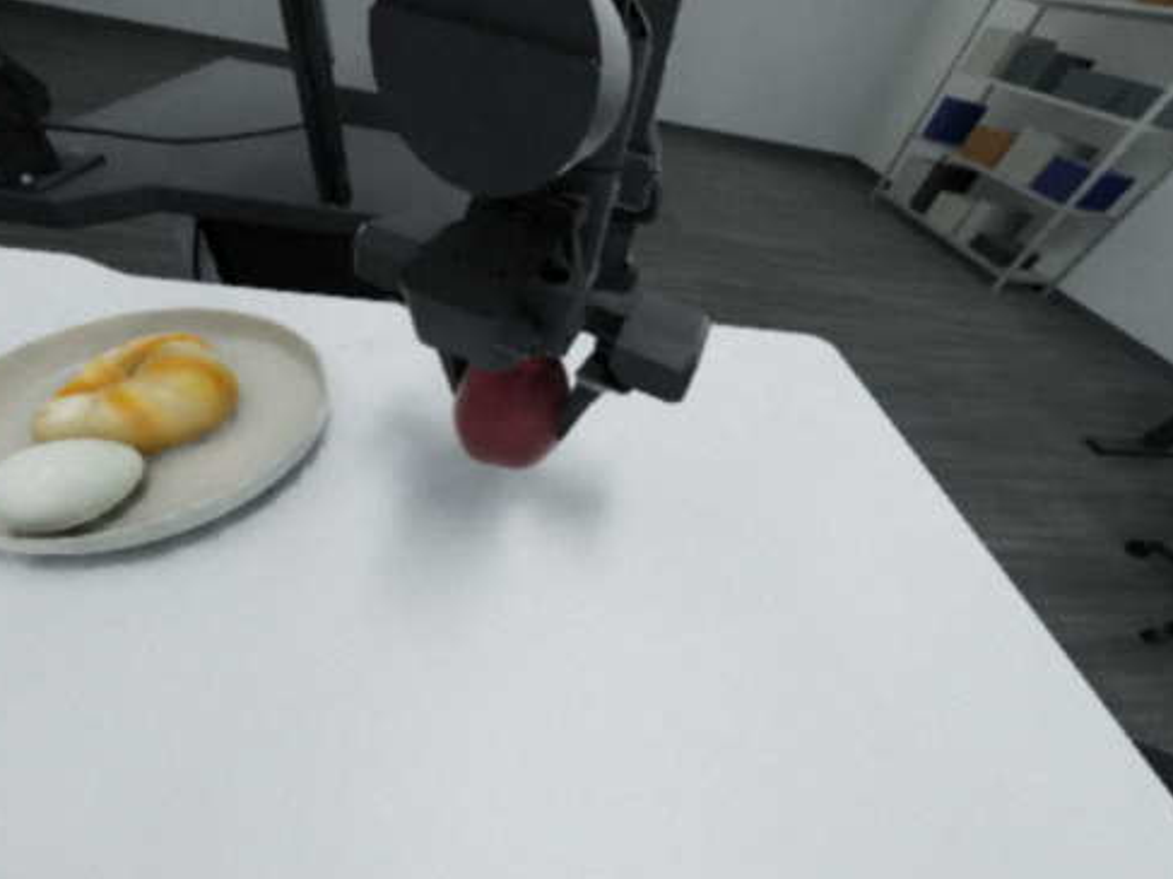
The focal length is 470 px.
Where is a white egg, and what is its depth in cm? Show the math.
Location: (37, 497)
Opposite edges: (49, 443), (76, 524)
Size in the image = sqrt((76 - 49)^2 + (524 - 443)^2) = 85 px
Actual size ≈ 4.6 cm
Depth = focal length * actual size / size in the image = 470 * 4.6 / 85 = 25.4 cm
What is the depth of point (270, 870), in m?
0.193
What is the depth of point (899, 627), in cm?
32.5
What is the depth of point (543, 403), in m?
0.269
